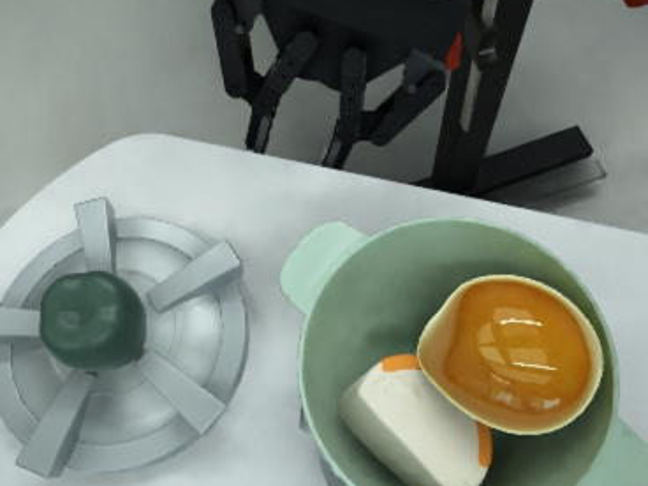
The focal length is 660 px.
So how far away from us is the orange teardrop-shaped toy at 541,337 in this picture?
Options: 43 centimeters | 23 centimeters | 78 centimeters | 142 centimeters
23 centimeters
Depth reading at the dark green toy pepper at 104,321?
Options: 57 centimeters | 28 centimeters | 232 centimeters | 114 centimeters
28 centimeters
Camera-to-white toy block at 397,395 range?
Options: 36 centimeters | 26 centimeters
26 centimeters
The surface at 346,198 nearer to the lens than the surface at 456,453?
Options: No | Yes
No
